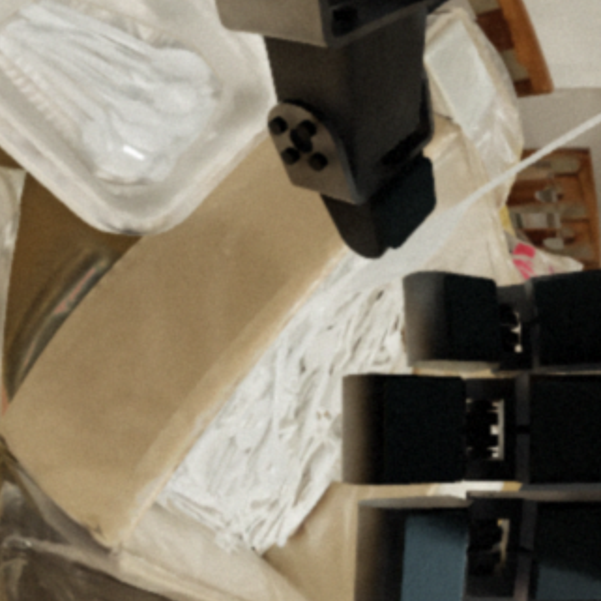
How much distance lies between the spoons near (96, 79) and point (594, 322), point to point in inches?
9.7

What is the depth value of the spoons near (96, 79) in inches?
7.5

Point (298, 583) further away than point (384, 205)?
yes

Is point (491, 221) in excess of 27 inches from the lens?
no

